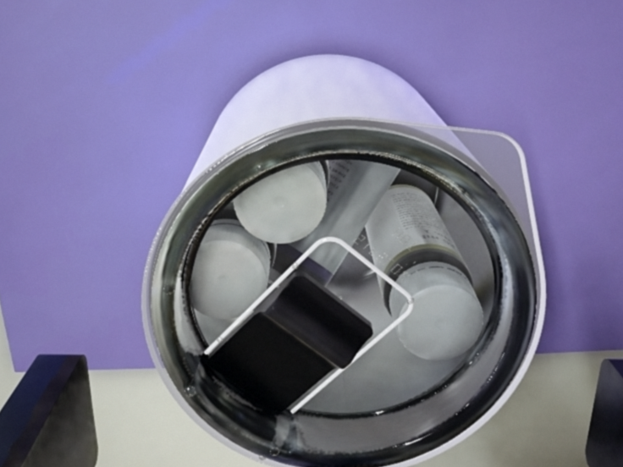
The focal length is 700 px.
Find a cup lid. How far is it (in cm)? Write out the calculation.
Location: (352, 359)
Endpoints: (141, 296), (545, 296)
Size in pixels = 545 - 141 = 404 px
Real size ≈ 8.5 cm
Distance = focal length × real size / size in pixels = 700 × 8.5 / 404 = 14.7 cm
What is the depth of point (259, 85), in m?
0.203
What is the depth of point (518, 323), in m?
0.149
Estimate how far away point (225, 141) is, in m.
0.155
